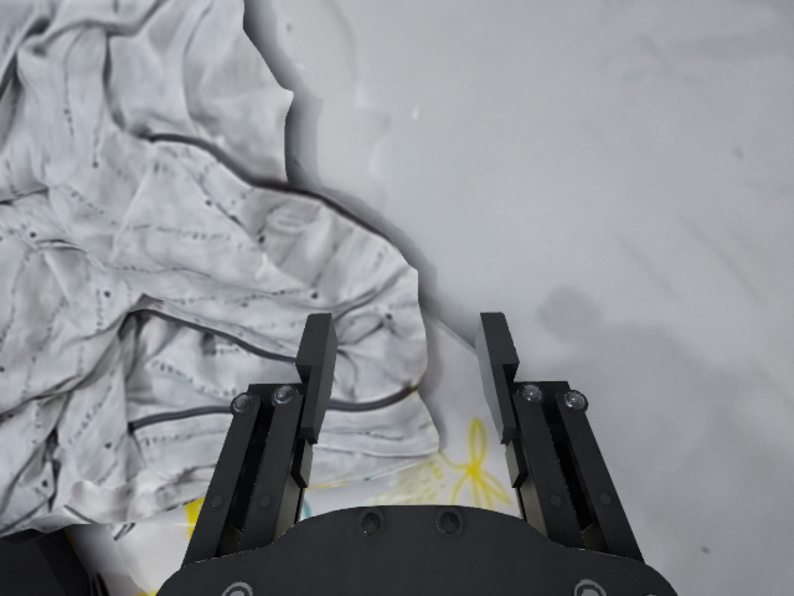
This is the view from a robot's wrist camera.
**Question:** Tell me the gap between the fingertips and point [60, 88]. Tell me briefly.
**Answer:** Measured from the fingertips, point [60, 88] is 162 mm away.

**Question:** Please say distance from gripper finger tip until point [532, 258]. Tell me briefly.
**Answer:** Point [532, 258] lies roughly 69 mm from the fingertips.

**Question:** Left of the end effector or right of it, where's point [53, 4]? Tell me briefly.
**Answer:** To line up with point [53, 4], the gripper must shift left.

**Question:** Still short of point [53, 4] after the jaws advance 70 mm straight ahead?
**Answer:** yes

